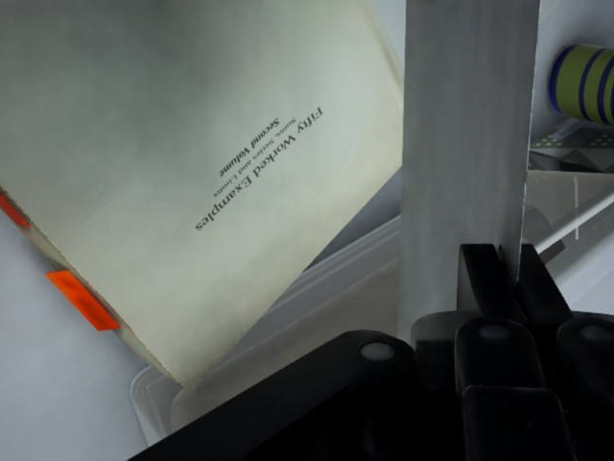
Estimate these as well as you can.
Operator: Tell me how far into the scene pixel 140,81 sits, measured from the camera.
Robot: 32 centimetres
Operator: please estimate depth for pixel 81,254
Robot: 33 centimetres
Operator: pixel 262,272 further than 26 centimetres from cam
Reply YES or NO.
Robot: YES
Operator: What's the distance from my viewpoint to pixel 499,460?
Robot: 9 centimetres
